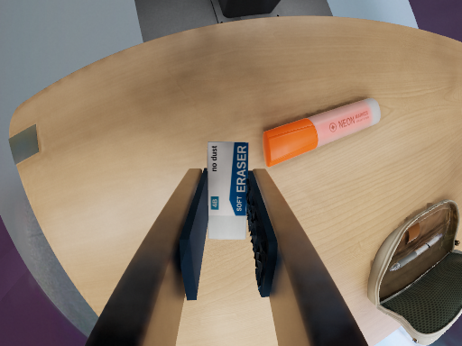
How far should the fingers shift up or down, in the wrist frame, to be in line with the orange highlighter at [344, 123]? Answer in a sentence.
In the wrist camera image, the vertical offset of the orange highlighter at [344, 123] from the gripper's pointing line is 2.7 cm up.
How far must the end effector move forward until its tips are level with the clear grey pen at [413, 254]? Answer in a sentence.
The forward distance from the fingertips along the gripper's pointing direction to the clear grey pen at [413, 254] is 8.1 cm.
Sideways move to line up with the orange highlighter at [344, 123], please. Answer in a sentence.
The TCP must translate sideways to align with the orange highlighter at [344, 123], by 9.1 cm to the right.
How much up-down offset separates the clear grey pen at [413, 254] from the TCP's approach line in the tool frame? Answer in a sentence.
According to the wrist camera, the clear grey pen at [413, 254] sits relative to the claw's center line at 14.4 cm down.
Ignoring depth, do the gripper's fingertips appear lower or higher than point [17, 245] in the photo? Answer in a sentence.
The gripper's fingertips are higher in the photo.
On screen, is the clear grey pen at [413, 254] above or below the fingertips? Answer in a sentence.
In the 2D image, the clear grey pen at [413, 254] is below the fingertips.
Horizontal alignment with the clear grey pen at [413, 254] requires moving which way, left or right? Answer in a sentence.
With the gripper as reference, the clear grey pen at [413, 254] sits to the right.
